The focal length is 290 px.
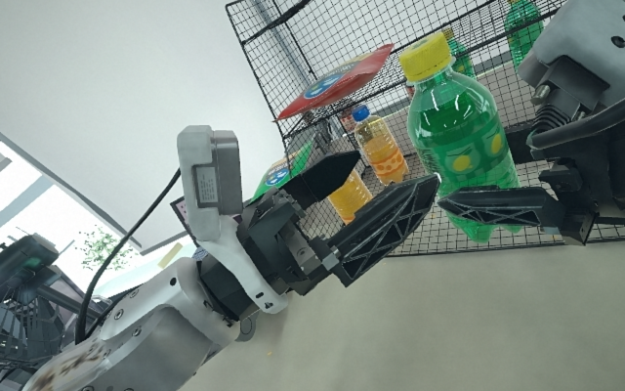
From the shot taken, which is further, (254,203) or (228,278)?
(254,203)

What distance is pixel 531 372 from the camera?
9.88 inches

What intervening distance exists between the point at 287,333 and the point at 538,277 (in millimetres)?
330

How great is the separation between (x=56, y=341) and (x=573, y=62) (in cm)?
149.2

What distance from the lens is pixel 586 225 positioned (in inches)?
6.07

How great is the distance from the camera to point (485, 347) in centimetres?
28.4

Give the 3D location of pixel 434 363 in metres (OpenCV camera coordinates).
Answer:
(0.126, 0.173, 0.298)

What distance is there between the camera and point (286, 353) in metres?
0.41

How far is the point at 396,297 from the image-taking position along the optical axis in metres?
0.38

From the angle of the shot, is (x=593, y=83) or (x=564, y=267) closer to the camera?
(x=593, y=83)

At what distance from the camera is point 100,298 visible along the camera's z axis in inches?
60.38

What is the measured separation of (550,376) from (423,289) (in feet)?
0.46

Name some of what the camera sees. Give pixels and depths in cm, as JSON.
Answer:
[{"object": "red chip bag", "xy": [307, 101], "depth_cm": 40.3}, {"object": "orange soda bottle", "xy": [387, 163], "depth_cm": 53.2}, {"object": "black wire rack", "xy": [496, 38], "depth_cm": 28.5}]

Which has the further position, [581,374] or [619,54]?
[581,374]

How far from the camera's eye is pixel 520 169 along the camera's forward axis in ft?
1.37

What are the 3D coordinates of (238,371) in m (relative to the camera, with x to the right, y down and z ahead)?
(-0.111, 0.266, 0.435)

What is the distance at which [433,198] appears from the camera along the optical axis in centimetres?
15.6

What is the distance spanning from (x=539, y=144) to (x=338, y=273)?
96 mm
